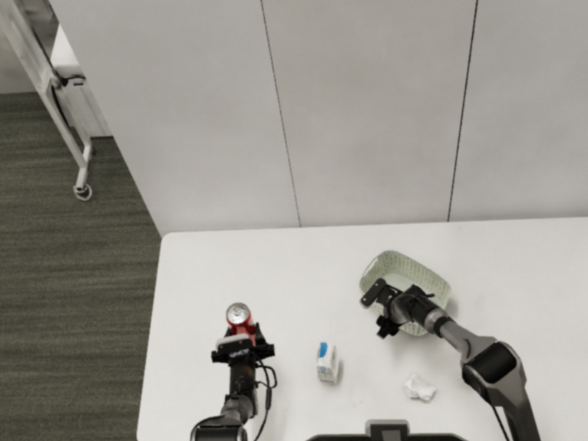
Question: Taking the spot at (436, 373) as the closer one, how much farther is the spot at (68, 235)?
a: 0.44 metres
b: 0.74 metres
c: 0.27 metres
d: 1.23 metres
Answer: d

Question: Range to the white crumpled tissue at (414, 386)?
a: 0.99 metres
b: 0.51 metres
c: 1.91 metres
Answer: c

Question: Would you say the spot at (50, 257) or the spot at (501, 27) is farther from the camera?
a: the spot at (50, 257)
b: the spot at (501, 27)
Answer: a

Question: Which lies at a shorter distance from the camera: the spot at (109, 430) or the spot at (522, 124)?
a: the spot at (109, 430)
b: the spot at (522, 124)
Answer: b

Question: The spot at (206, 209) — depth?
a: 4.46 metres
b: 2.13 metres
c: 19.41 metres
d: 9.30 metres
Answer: b

